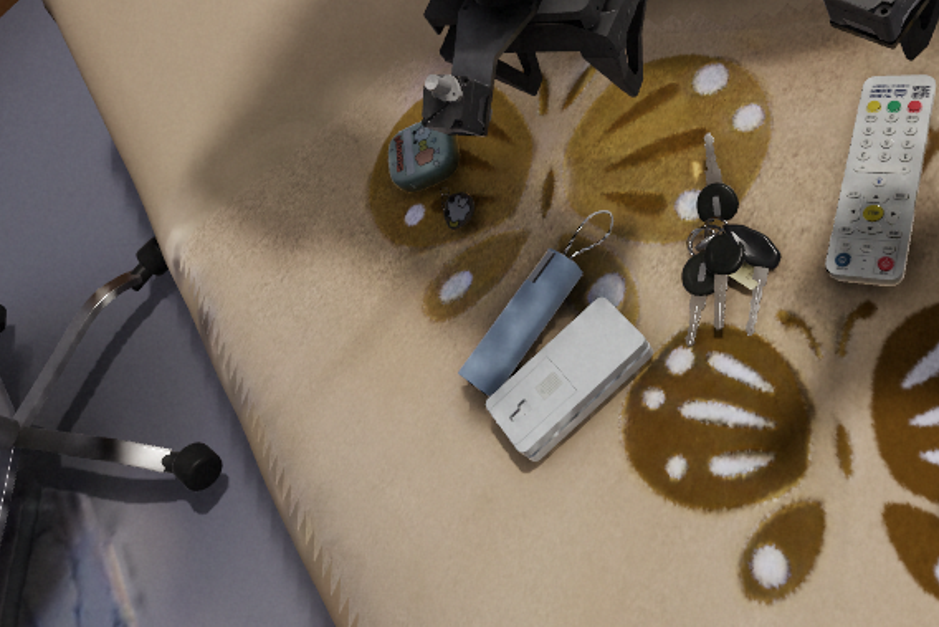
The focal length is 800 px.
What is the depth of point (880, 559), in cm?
41.9
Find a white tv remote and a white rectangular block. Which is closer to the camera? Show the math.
White tv remote: at (881, 235), depth ≈ 47.6 cm
White rectangular block: at (549, 387), depth ≈ 52.6 cm
Comparison: 47.6 < 52.6
Answer: white tv remote
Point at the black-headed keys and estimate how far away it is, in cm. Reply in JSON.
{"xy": [724, 260], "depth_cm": 52.5}
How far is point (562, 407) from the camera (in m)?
0.515
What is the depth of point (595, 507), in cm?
49.7
